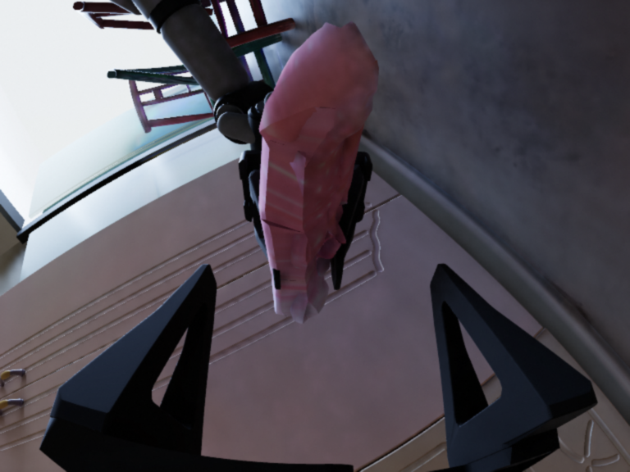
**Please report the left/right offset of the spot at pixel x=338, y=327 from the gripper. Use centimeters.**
3.3 right

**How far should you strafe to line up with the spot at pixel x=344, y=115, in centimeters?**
0.6 right

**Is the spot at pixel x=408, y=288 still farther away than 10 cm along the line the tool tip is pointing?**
yes

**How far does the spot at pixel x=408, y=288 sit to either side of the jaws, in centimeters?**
15.4 right

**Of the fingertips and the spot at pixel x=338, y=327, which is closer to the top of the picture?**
the fingertips

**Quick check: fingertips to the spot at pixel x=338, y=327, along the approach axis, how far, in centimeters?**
18.8

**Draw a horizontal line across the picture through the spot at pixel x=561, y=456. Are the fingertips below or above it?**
above

